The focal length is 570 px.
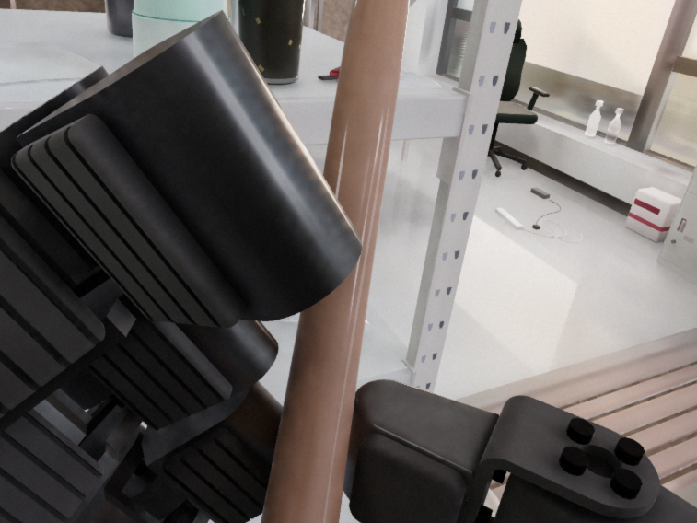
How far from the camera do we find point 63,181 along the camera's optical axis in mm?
46

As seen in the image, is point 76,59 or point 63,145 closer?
point 63,145

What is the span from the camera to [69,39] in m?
0.754

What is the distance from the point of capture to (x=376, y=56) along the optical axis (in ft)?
0.352

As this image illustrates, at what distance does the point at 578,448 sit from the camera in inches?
3.46

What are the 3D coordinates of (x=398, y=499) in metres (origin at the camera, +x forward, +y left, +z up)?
(0.096, -0.008, -0.039)

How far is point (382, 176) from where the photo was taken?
0.106 metres

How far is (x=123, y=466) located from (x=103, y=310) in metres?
0.057

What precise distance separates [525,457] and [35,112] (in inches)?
3.13

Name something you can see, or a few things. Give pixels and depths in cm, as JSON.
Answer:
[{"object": "light brown clothes hanger", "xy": [335, 354], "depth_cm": 9.8}]

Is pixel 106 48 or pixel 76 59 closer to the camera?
pixel 76 59

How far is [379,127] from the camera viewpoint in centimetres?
10.6

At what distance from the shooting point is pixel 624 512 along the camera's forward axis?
82 mm

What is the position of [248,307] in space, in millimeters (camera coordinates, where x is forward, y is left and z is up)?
(50, 9, -4)

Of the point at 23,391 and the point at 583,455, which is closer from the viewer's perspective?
the point at 23,391

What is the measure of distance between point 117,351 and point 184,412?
0.016 m

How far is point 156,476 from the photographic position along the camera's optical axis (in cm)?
11.3
